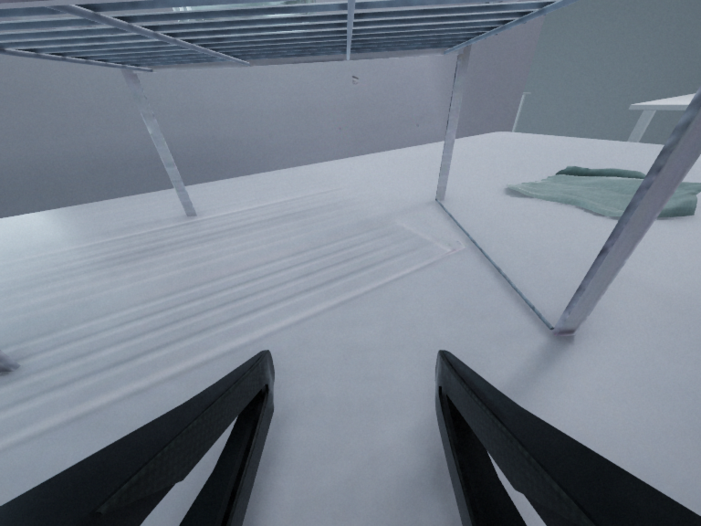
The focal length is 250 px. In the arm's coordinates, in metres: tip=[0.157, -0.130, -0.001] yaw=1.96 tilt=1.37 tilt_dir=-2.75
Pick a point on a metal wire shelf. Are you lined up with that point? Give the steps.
Metal wire shelf: pixel (686, 153)
Where the gripper would land if lowered vertically: (354, 408)
Gap right in the image ≈ 0.123 m
Gap up in the image ≈ 0.041 m
Image right, in the arm's axes = (cos(yaw), sin(yaw)) = (cos(1.96), sin(1.96)) = (-0.379, 0.925)
Image up, in the arm's axes = (-sin(yaw), cos(yaw)) = (-0.925, -0.379)
Move = gap right * image right + gap up * image up = 0.123 * (-0.379, 0.925) + 0.041 * (-0.925, -0.379) = (-0.085, 0.098) m
Goal = tip + move = (0.157, -0.130) + (-0.085, 0.098) = (0.072, -0.032) m
Length of the move = sqrt((-0.085)^2 + 0.098^2) = 0.130 m
Lined up (within 0.02 m)? 0.130 >= 0.02, so no
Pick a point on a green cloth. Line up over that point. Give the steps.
Green cloth: pixel (566, 184)
Where the gripper would land if lowered vertically: (354, 408)
Gap right in the image ≈ 0.287 m
Gap up in the image ≈ 0.286 m
Image right, in the arm's axes = (cos(yaw), sin(yaw)) = (cos(1.96), sin(1.96)) = (-0.379, 0.925)
Image up, in the arm's axes = (-sin(yaw), cos(yaw)) = (-0.925, -0.379)
Move = gap right * image right + gap up * image up = 0.287 * (-0.379, 0.925) + 0.286 * (-0.925, -0.379) = (-0.373, 0.157) m
Goal = tip + move = (0.157, -0.130) + (-0.373, 0.157) = (-0.216, 0.027) m
Length of the move = sqrt((-0.373)^2 + 0.157^2) = 0.405 m
Lined up already (within 0.02 m)? 0.405 >= 0.02, so no
